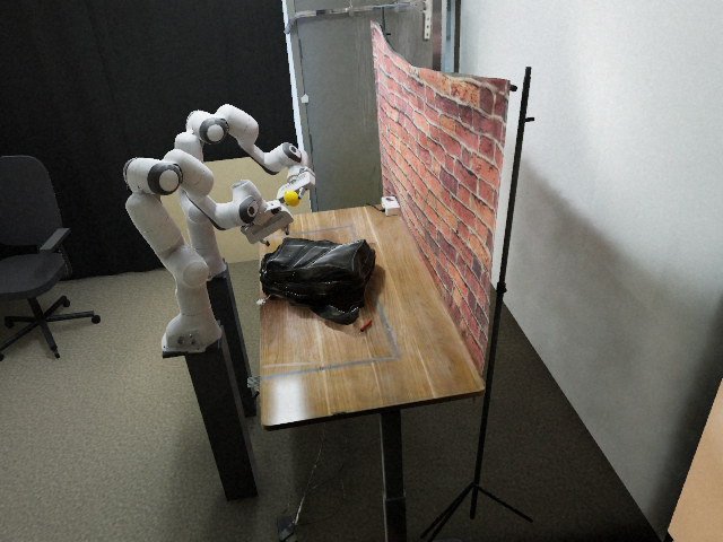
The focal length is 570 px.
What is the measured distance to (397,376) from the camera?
76.32 inches

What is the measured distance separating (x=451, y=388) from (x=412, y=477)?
945 mm

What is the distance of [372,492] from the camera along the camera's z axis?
2.571 metres

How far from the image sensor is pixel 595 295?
254.3 cm

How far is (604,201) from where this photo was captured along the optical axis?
7.754 ft

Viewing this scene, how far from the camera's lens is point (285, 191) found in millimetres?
2471

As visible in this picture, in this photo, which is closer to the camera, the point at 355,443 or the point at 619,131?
the point at 619,131

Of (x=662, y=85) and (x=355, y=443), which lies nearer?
(x=662, y=85)

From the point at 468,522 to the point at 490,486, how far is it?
0.216 metres

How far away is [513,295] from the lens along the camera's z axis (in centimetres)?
355.5

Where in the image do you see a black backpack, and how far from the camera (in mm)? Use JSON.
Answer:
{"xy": [338, 279], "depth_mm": 2205}

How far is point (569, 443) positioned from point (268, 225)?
1761 millimetres

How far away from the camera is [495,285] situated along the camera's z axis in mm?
3865

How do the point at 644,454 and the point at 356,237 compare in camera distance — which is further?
the point at 356,237

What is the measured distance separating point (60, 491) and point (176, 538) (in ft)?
2.225

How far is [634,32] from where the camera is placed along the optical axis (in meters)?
2.021

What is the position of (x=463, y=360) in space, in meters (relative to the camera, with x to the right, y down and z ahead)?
(0.355, 0.312, 1.985)

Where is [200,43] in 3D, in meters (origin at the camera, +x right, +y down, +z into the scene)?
(-1.016, -1.436, 3.607)
